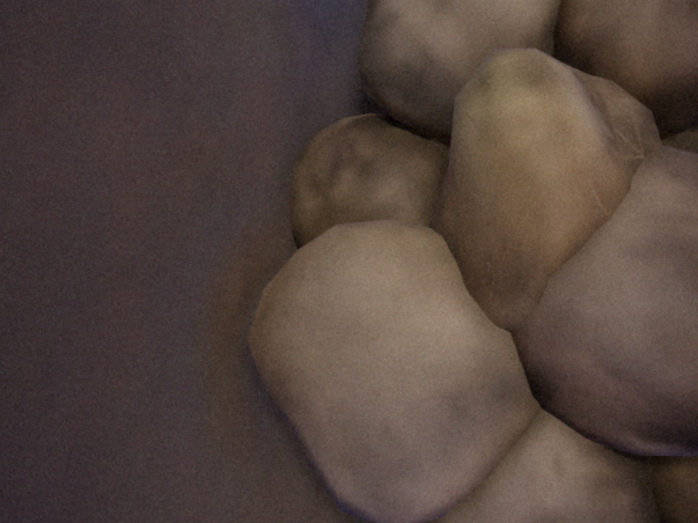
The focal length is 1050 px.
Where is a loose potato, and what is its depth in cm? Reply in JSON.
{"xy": [533, 154], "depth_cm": 15.6}
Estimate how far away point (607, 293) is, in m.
0.153
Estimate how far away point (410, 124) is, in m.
0.207
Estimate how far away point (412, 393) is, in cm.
16.8
